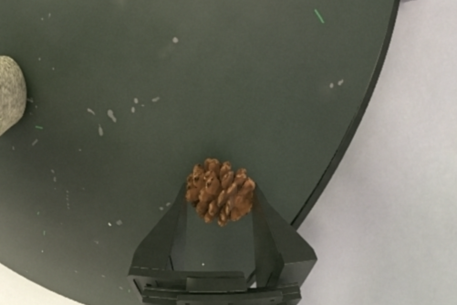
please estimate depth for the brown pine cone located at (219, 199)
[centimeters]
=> 13.9 centimeters
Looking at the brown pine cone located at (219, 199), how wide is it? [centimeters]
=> 5.1 centimeters
